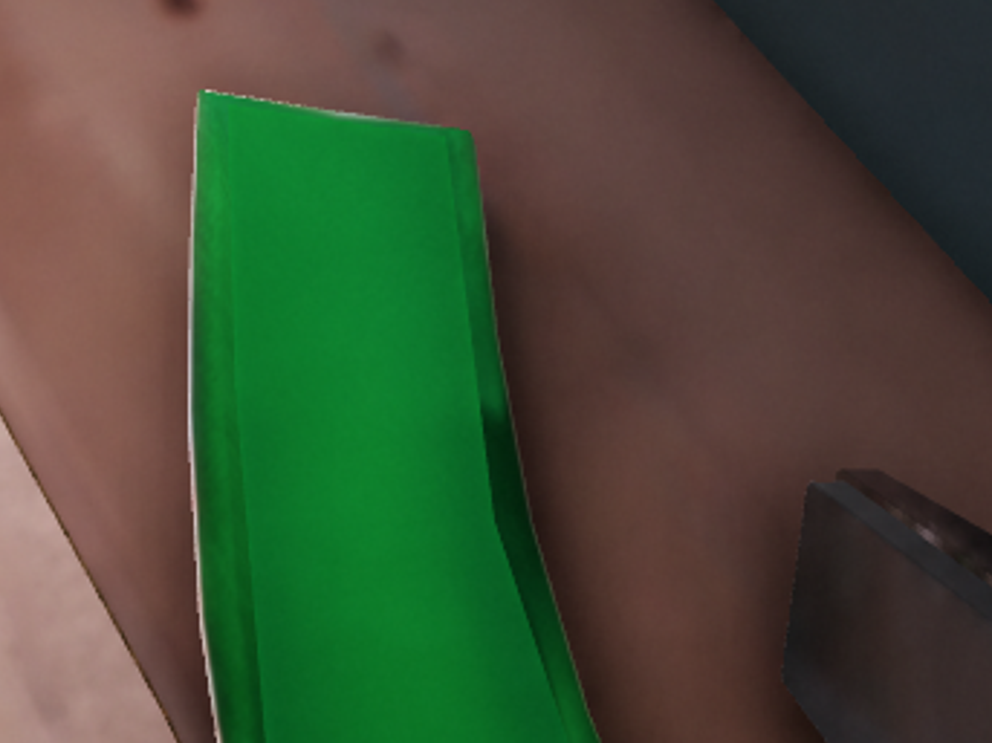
left or right for the spot at x=631, y=33
Reply in plain English.
Compared with the jaws, the spot at x=631, y=33 is off to the right.
From the wrist camera, does the spot at x=672, y=91 show up left or right of the gripper? Reply in plain English.
In the photo, the spot at x=672, y=91 is found to the right of the gripper.
So if I just push forward from here, do I pass within 2.6cm of the spot at x=415, y=137? (yes/no)
No
What's the vertical misalignment between the gripper heading and the spot at x=631, y=33, seen in the wrist cam? Reply in plain English.
Measured in the wrist cam image, the spot at x=631, y=33's vertical distance from the end effector's aim line is 4.9cm up.
How far must I push the gripper forward so the fingertips line up with the spot at x=672, y=91? Reply in plain English.
Along the gripper's pointing direction, the spot at x=672, y=91 lies ahead of the fingertips by 5.1cm.
Suppose you drive the end effector forward by 10cm. Would you still come up short of the spot at x=631, y=33? (yes/no)
No
To aim at the spot at x=672, y=91, must I shift up or down in what my camera sees? Reply in plain English.
Per the wrist feed, pointing the jaws at the spot at x=672, y=91 needs a move up.
